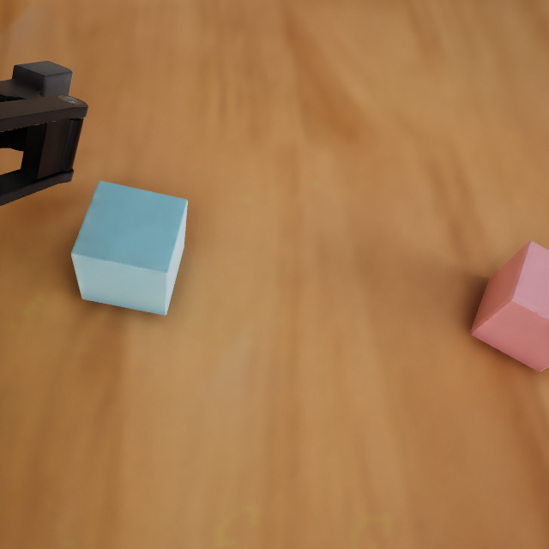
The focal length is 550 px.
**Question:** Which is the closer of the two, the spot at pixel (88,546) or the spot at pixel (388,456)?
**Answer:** the spot at pixel (88,546)

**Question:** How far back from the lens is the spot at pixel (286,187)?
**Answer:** around 236 mm

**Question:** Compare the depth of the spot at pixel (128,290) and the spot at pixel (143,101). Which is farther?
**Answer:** the spot at pixel (143,101)

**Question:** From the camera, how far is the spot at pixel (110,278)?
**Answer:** around 178 mm

